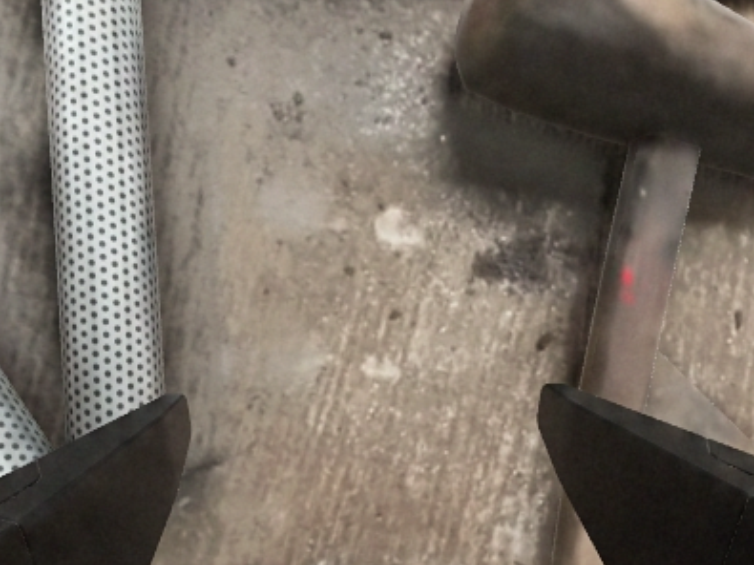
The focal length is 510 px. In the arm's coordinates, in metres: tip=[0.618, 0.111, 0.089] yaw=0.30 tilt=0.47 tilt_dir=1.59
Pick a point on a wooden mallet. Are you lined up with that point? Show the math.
Wooden mallet: at (670, 84)
Where the gripper would land: (308, 391)
Offset right in the image ≈ 0.163 m
Offset up in the image ≈ 0.137 m
Image right, in the arm's axes = (cos(yaw), sin(yaw)) = (cos(0.30), sin(0.30)) = (0.955, 0.296)
Image up, in the arm's axes = (-sin(yaw), cos(yaw)) = (-0.296, 0.955)
Move = offset right × image right + offset up × image up = 0.163 × (0.955, 0.296) + 0.137 × (-0.296, 0.955) = (0.115, 0.179) m
Target = tip + move = (0.618, 0.111) + (0.115, 0.179) = (0.733, 0.290) m
Length of the move = √(0.115² + 0.179²) = 0.213 m
Lined up (within 0.02 m)? 0.213 ≥ 0.02, so no
